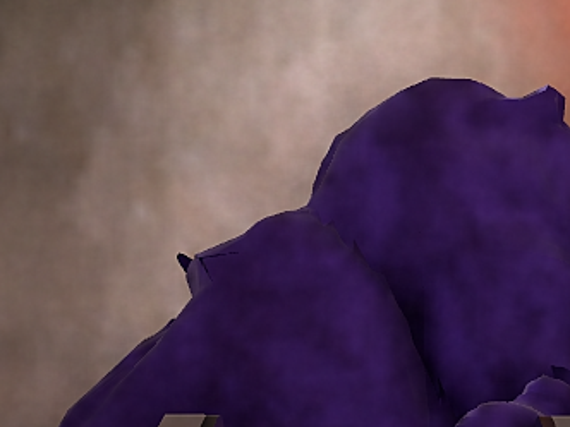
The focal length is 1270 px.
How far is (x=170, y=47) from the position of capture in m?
0.273

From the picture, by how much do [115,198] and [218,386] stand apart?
0.275ft

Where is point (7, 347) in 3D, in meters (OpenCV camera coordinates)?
(-0.049, 0.024, 0.227)

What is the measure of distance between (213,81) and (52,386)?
77 mm

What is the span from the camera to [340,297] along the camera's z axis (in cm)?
18.4

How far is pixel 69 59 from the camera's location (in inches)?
10.71

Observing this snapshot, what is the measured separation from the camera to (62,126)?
0.853 feet

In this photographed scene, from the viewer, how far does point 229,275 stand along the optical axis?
18.8cm

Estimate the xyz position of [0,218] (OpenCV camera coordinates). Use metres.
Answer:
(-0.054, 0.001, 0.246)

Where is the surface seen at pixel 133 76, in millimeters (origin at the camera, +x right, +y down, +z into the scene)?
(-31, -28, 268)

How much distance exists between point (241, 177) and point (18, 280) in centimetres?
4.6

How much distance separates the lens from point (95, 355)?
0.738 feet

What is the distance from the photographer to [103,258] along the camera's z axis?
0.239 m

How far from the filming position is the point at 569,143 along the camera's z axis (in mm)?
213

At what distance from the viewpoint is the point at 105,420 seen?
0.182 meters
